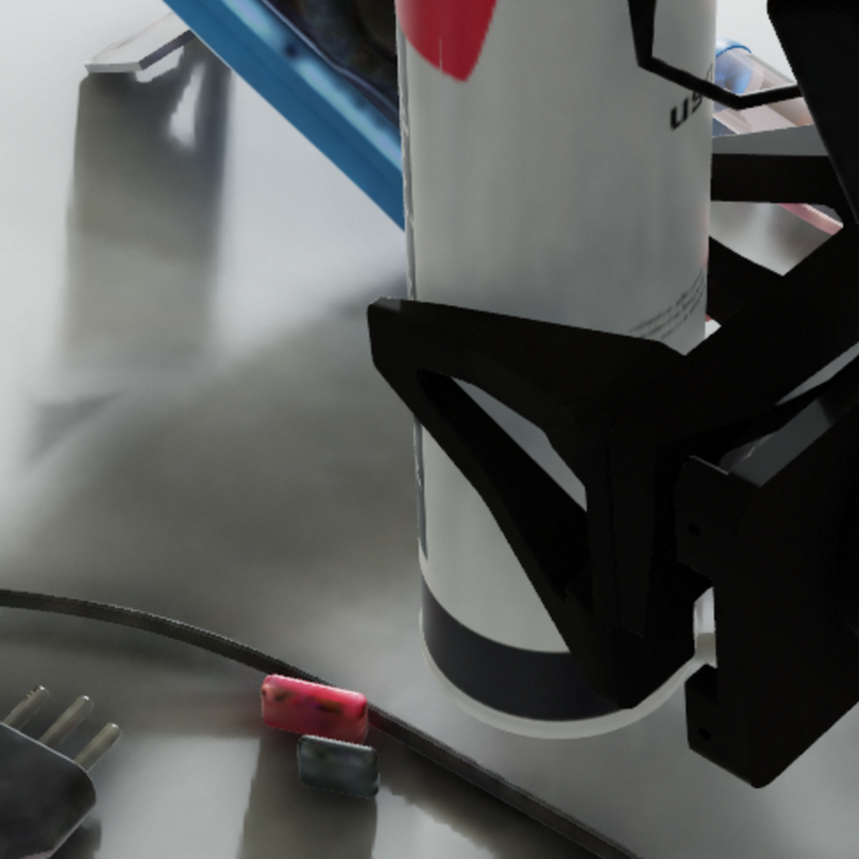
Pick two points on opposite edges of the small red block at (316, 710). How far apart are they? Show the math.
Real size ≈ 2.3 cm
Edge pixels: (261, 698), (367, 721)
Apparent size = √((367 - 261)² + (721 - 698)²) = 108 px
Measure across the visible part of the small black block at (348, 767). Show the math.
Real size ≈ 1.7 cm
Edge pixels: (299, 758), (379, 774)
Apparent size = √((379 - 299)² + (774 - 758)²) = 82 px
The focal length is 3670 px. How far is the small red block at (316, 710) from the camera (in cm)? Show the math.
Depth = focal length × real size / apparent size = 3670 × 2.3 / 108 = 78.2 cm
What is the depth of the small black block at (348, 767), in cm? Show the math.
Depth = focal length × real size / apparent size = 3670 × 1.7 / 82 = 76.1 cm
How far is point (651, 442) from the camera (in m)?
0.56
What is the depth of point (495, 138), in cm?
59.1
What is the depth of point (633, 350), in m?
0.58
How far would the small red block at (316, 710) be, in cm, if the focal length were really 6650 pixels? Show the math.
Depth = focal length × real size / apparent size = 6650 × 2.3 / 108 = 141.6 cm
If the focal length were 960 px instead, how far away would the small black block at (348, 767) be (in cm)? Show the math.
Depth = focal length × real size / apparent size = 960 × 1.7 / 82 = 19.9 cm
